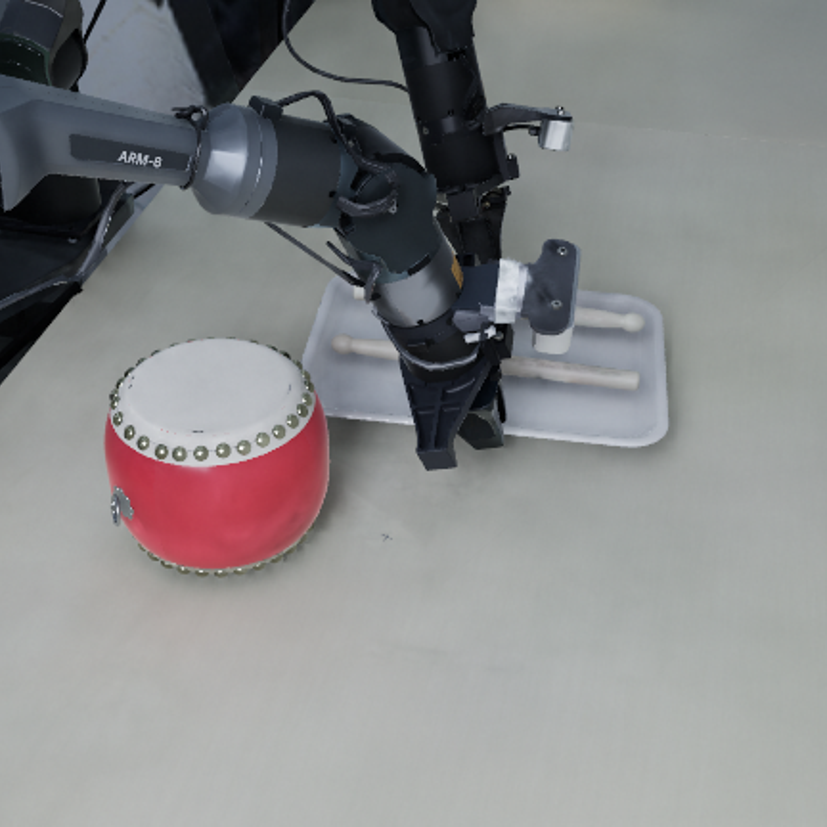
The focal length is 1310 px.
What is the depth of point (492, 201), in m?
1.032
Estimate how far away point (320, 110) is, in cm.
137.8
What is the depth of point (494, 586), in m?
0.801
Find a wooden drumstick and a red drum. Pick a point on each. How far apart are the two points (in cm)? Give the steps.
Wooden drumstick: pixel (571, 374), depth ~ 94.1 cm
Red drum: pixel (226, 500), depth ~ 75.1 cm
Offset in the image plane ~ 23.5 cm
Depth offset = 94.1 - 75.1 = 19.0 cm
Distance = sqrt(offset in the image plane**2 + depth offset**2) = sqrt(23.5**2 + 19.0**2) = 30.2 cm
